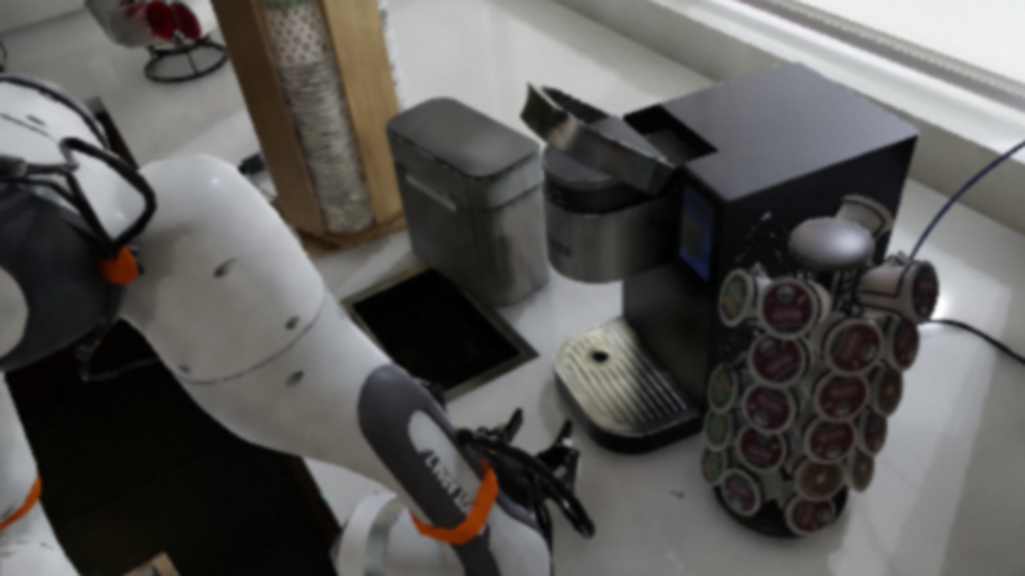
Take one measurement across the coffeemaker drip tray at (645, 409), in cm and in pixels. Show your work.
Real span ≈ 13.3 cm
Edge pixels: (582, 427), (660, 361)
Span in pixels = √((660 − 582)² + (427 − 361)²) = 102 px
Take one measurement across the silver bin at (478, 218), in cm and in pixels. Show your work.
Real span ≈ 30.8 cm
Edge pixels: (453, 99), (498, 307)
Span in pixels = √((498 − 453)² + (307 − 99)²) = 213 px
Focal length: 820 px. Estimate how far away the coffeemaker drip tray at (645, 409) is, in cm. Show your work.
Depth = focal length × real span ÷ span in pixels = 820 × 13.3 ÷ 102 = 106.9 cm
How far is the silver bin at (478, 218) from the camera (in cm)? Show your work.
Depth = focal length × real span ÷ span in pixels = 820 × 30.8 ÷ 213 = 118.6 cm
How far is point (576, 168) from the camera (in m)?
0.83
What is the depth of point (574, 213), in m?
0.84
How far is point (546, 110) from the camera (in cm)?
76.8
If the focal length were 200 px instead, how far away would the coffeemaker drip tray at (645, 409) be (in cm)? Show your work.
Depth = focal length × real span ÷ span in pixels = 200 × 13.3 ÷ 102 = 26.1 cm
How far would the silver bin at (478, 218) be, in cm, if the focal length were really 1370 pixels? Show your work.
Depth = focal length × real span ÷ span in pixels = 1370 × 30.8 ÷ 213 = 198.1 cm
